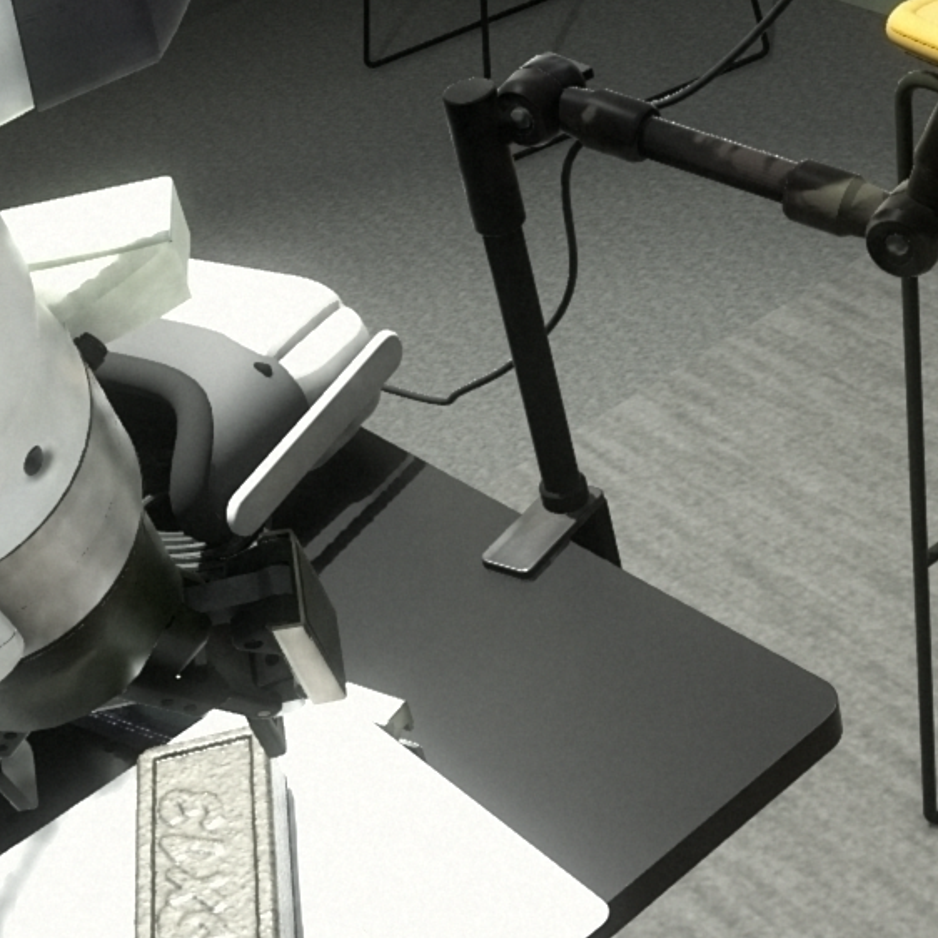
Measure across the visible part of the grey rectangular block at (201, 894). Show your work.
Real size ≈ 5.7 cm
Endpoints: (133, 898), (295, 889)
Size in pixels = √((295 - 133)² + (898 - 889)²) = 162 px
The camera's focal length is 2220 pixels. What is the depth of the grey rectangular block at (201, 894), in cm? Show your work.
Depth = focal length × real size / size in pixels = 2220 × 5.7 / 162 = 78.1 cm
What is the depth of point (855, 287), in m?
2.597
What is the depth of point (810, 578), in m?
2.172
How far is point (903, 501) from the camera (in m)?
2.246
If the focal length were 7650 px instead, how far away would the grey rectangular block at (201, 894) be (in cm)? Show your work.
Depth = focal length × real size / size in pixels = 7650 × 5.7 / 162 = 269.2 cm
